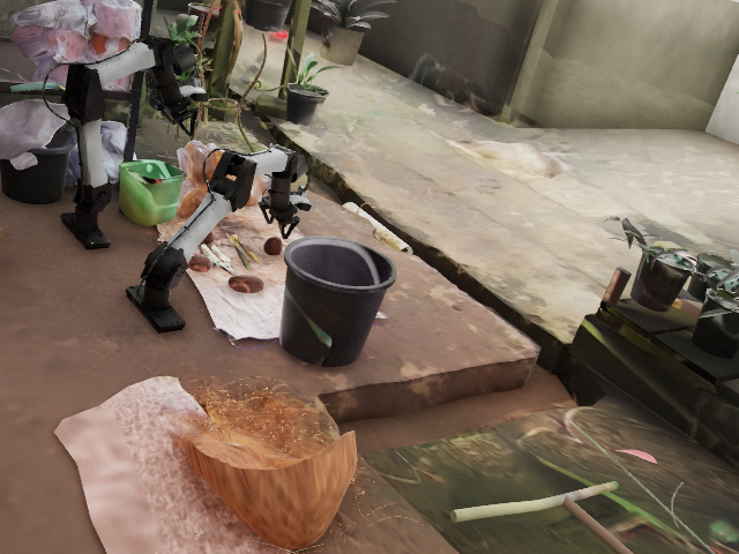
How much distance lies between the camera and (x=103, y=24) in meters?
2.29

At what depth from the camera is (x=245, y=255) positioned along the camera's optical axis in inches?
93.10

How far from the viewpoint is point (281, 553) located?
1355 millimetres

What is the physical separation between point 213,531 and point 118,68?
4.094 feet

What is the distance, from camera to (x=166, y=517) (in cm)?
136.5

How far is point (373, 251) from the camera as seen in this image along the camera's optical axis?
6.617 feet

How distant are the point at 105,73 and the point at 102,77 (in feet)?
0.05

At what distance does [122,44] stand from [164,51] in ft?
1.04

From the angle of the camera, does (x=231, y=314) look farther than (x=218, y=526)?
Yes

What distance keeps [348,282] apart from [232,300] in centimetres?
31.2

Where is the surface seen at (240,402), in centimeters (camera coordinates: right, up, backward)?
(-27.7, -26.9, -170.8)

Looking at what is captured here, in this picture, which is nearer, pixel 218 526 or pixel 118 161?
pixel 218 526

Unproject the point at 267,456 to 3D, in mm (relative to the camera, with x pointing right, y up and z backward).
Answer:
(-197, -346, -1534)

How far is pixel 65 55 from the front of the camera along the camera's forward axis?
89.98 inches

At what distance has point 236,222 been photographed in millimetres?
2554

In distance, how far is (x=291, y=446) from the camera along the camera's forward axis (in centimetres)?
161.2

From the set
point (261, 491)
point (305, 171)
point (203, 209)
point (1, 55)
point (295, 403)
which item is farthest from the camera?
point (1, 55)
